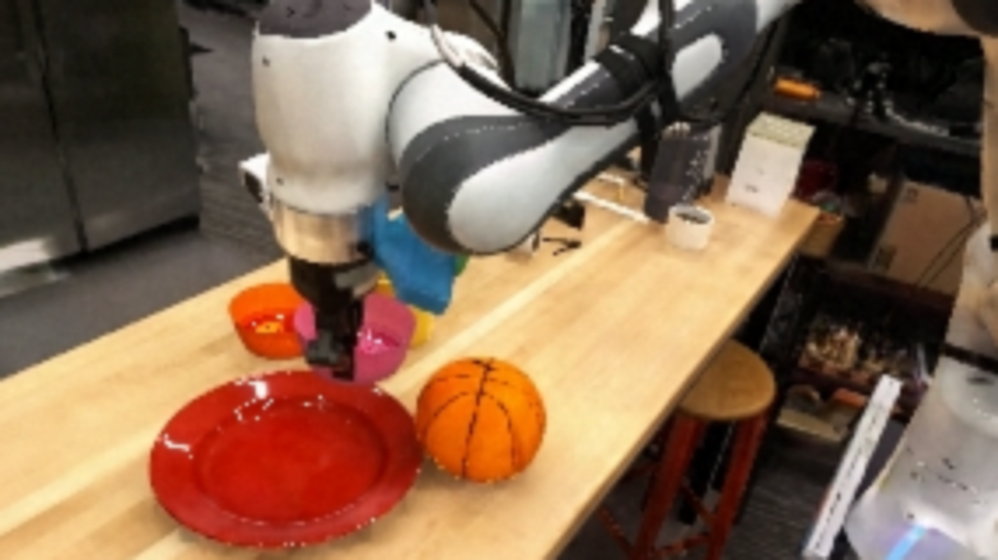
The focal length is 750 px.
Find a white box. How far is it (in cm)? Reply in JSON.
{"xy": [772, 162], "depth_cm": 150.3}
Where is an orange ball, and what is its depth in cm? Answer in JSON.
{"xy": [499, 414], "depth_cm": 74.7}
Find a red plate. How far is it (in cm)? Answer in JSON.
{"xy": [344, 439], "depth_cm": 81.3}
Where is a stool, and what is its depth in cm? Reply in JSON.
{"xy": [712, 397], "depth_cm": 155.1}
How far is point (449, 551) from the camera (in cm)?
71.8
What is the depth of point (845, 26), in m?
2.112
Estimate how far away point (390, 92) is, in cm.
50.9
